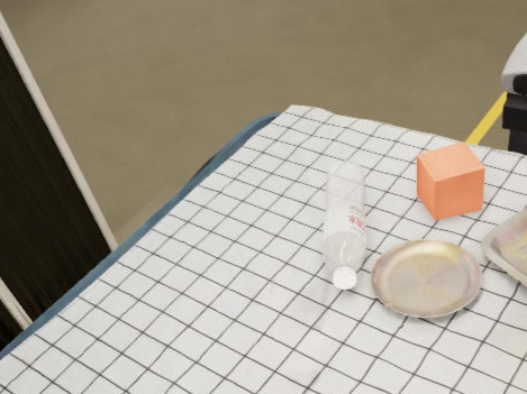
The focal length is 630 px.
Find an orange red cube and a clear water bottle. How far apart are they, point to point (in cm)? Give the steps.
Orange red cube: at (442, 195), depth ≈ 83.4 cm
Clear water bottle: at (351, 235), depth ≈ 79.4 cm
Offset in the image plane ≈ 13.6 cm
Depth offset = 83.4 − 79.4 = 4.0 cm
Straight-line distance = √(offset in the image plane² + depth offset²) = √(13.6² + 4.0²) = 14.2 cm
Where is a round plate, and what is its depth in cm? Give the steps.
Position in the image: (420, 286)
Opposite edges: (371, 278), (481, 278)
Size in pixels = 481 − 371 = 110 px
Actual size ≈ 13.5 cm
Distance = focal length × actual size / size in pixels = 630 × 13.5 / 110 = 77.3 cm
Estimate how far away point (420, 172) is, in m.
0.86
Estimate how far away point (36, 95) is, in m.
1.15
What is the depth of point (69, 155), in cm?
125.1
